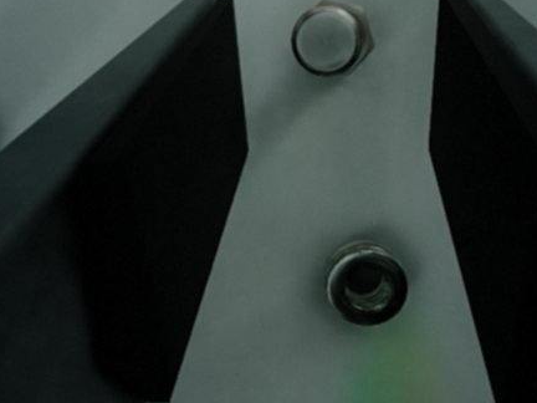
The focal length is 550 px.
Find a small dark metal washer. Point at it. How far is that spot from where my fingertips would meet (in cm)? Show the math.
Where the fingertips would meet: pixel (338, 76), depth ≈ 9.2 cm
Small dark metal washer: pixel (380, 259), depth ≈ 13.2 cm
Forward = object depth - fingertip depth = 13.2 - 9.2 = 4.0 cm
Right of the fingertips ≈ 1.2 cm
Down from the fingertips ≈ 4.0 cm
Total distance = √(forward² + right² + down²) = √(4.0² + 1.2² + 4.0²) = 5.8 cm
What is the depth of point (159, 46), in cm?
6.2
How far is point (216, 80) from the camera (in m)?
0.075
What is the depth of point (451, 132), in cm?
7.5
